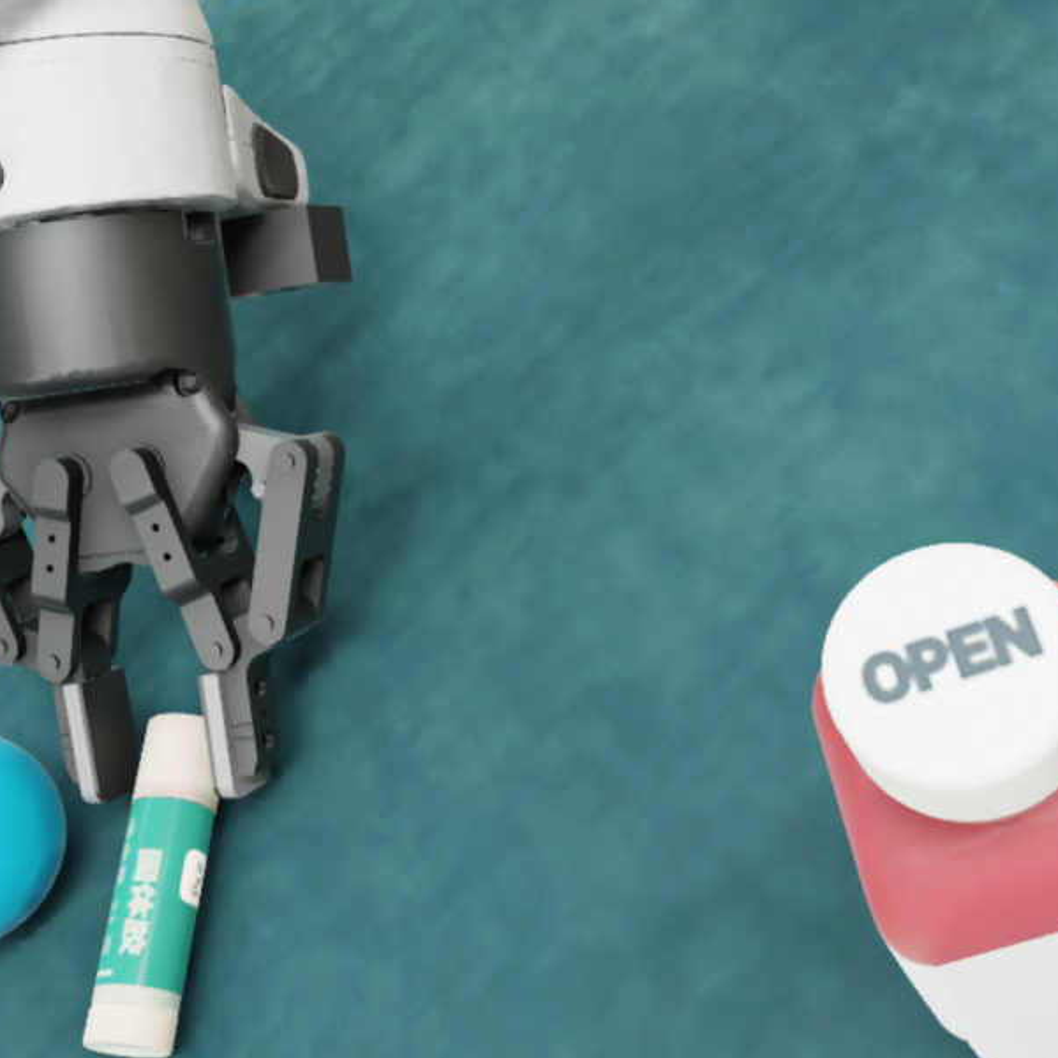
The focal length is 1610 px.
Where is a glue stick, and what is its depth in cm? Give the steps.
Location: (175, 870)
Endpoints: (109, 919), (192, 936)
Apparent size = √((192 − 109)² + (936 − 919)²) = 85 px
Real size ≈ 2.4 cm
Distance = focal length × real size / apparent size = 1610 × 2.4 / 85 = 45.5 cm
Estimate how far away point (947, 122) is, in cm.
52.9
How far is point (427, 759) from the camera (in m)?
0.48
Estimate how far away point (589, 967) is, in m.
0.43
